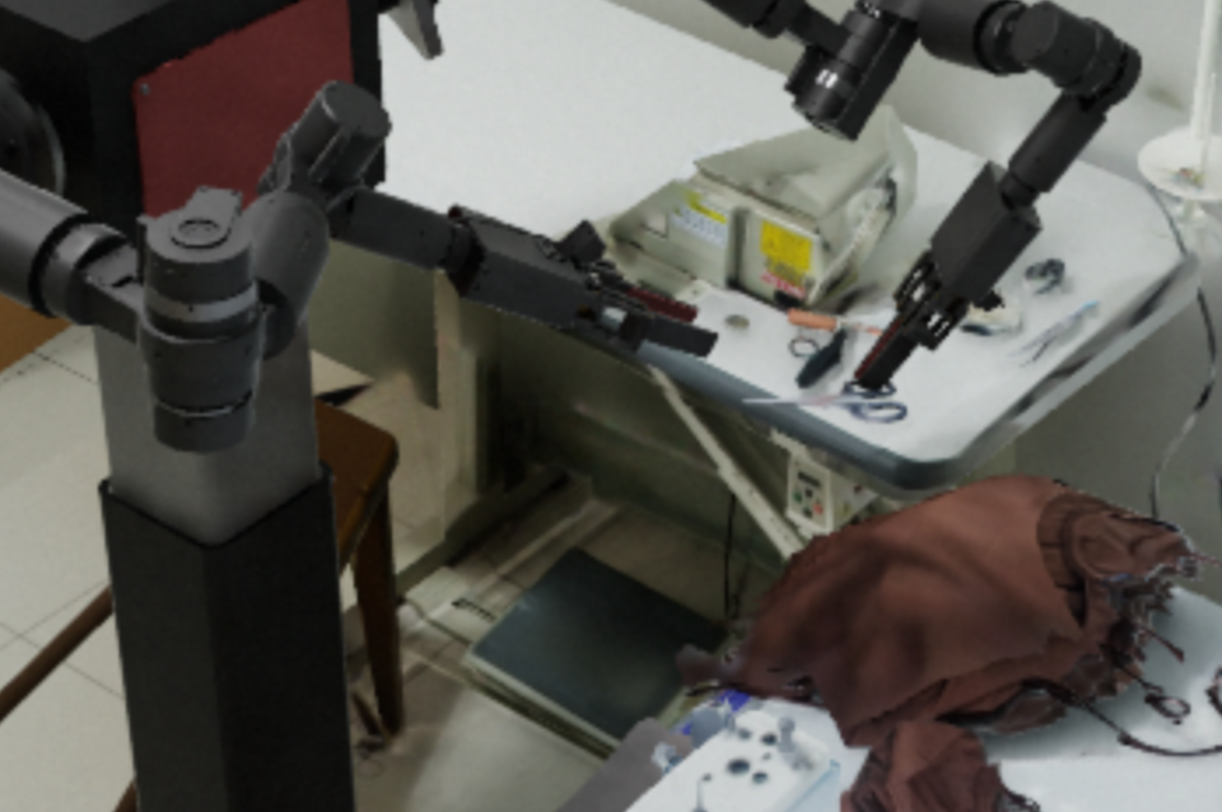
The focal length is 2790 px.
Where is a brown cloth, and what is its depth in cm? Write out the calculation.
Position in the image: (957, 551)
Edge pixels: (687, 685), (1039, 553)
Size in the image = √((1039 - 687)² + (685 - 553)²) = 376 px
Actual size ≈ 31.4 cm
Distance from the camera = focal length · actual size / size in the image = 2790 · 31.4 / 376 = 233.0 cm
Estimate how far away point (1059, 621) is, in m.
2.258
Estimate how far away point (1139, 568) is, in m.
2.307
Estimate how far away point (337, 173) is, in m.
2.041
